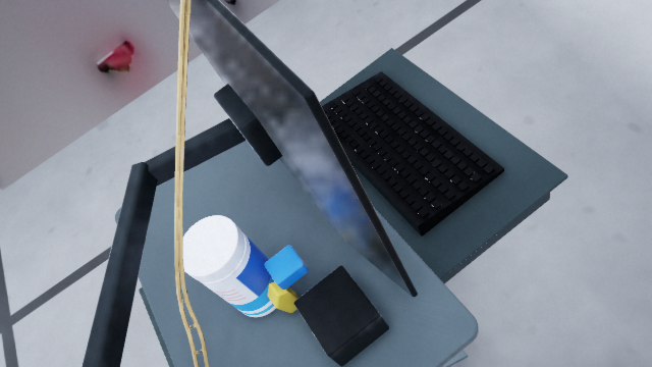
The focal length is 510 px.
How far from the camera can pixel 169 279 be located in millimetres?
1020

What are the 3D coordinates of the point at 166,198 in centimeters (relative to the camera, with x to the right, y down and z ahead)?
(-35.8, 3.3, 114.6)

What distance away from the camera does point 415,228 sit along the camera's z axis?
40.03 inches

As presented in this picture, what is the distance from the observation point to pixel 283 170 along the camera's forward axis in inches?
42.31

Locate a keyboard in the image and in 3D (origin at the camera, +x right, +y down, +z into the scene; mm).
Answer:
(372,136), at (104, -106, 1145)

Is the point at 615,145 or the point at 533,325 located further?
the point at 615,145

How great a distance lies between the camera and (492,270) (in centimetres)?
173.4

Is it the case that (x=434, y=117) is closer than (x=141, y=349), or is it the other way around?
(x=434, y=117)

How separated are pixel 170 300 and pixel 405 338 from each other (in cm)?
46.8

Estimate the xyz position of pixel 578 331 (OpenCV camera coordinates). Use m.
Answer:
(0.764, 0.449, 1.547)

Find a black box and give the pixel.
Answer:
[349,330]

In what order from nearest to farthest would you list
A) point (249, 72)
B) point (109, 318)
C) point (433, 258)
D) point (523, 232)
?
point (249, 72) → point (109, 318) → point (433, 258) → point (523, 232)

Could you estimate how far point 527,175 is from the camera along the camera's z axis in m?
1.006

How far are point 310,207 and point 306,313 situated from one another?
25.2 cm

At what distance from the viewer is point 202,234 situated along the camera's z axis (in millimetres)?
799

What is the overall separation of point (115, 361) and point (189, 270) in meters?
0.199

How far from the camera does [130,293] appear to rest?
64.4 centimetres

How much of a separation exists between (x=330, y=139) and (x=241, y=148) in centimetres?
69.4

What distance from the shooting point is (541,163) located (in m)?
1.010
